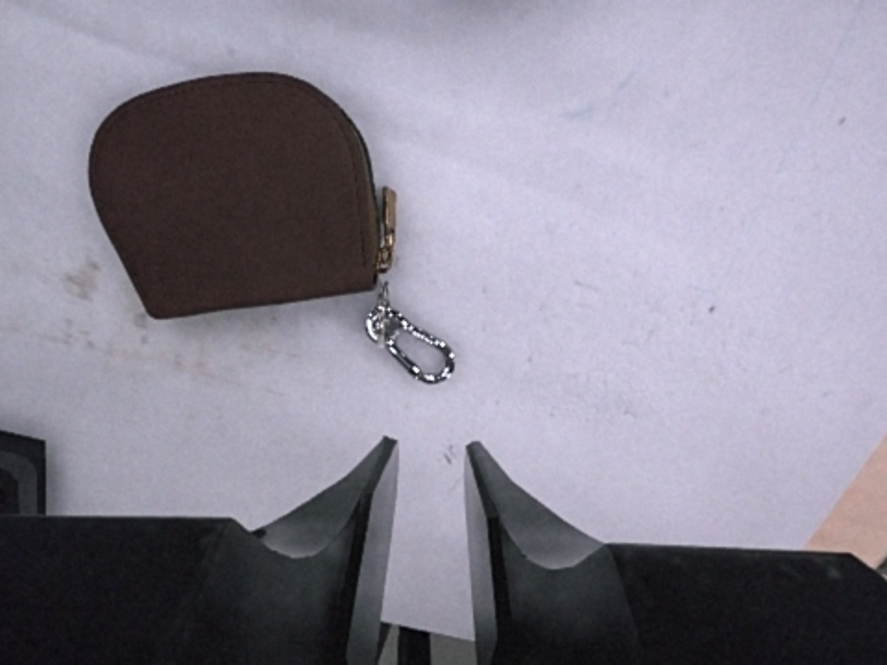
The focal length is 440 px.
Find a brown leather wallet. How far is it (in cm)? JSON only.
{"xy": [198, 163], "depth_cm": 16.8}
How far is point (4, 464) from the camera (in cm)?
21.3
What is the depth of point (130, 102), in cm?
16.4
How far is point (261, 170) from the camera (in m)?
0.169
